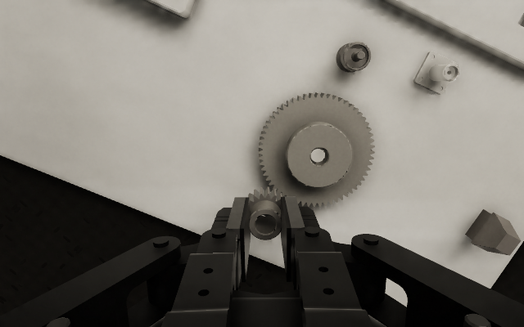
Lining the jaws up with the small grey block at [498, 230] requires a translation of one hundred twenty-six millimetres to the right and sixteen millimetres down.
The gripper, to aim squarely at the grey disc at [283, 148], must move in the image up.
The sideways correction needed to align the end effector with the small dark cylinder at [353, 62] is forty-four millimetres to the right.
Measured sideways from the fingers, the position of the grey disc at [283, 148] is ten millimetres to the right.
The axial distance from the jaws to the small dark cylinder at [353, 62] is thirty-three millimetres.
